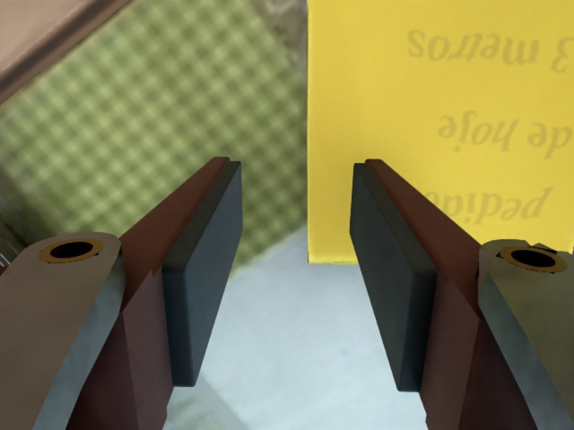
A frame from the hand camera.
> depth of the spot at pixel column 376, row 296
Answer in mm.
77 millimetres
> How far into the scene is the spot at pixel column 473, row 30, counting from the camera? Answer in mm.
105 millimetres
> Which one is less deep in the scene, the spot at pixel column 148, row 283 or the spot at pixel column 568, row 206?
the spot at pixel column 148, row 283
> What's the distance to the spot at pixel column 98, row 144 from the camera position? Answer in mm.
120 millimetres
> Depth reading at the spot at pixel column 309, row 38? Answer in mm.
107 millimetres
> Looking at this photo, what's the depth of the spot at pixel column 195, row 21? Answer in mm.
110 millimetres
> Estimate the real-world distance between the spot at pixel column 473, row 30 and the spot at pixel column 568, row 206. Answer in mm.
55 millimetres
